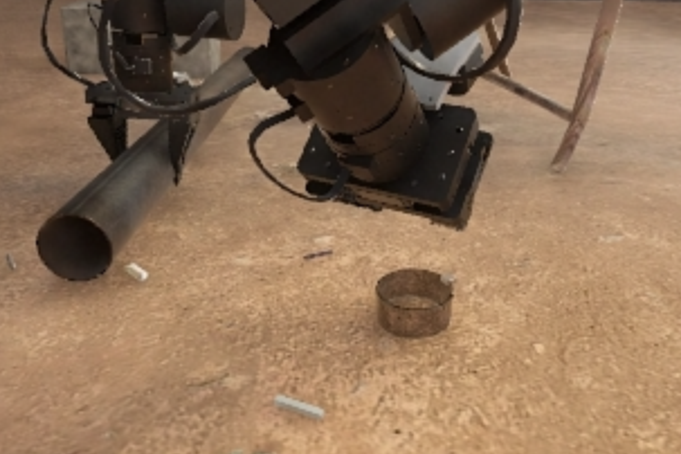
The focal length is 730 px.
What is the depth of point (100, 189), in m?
0.605
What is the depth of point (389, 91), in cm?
37.6
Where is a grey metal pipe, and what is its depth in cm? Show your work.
Location: (115, 216)
Edges: (93, 180), (137, 229)
Apparent span = sqrt((137 - 93)^2 + (229 - 180)^2) = 66 px
Real span ≈ 5.7 cm
Distance = focal length * real span / apparent span = 730 * 5.7 / 66 = 63.0 cm
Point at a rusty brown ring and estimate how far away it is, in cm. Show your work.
Location: (421, 327)
Edges: (375, 299), (451, 308)
Apparent span = sqrt((451 - 375)^2 + (308 - 299)^2) = 77 px
Real span ≈ 5.7 cm
Distance = focal length * real span / apparent span = 730 * 5.7 / 77 = 54.0 cm
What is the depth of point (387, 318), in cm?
54.7
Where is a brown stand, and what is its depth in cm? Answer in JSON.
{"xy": [592, 73], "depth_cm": 87.5}
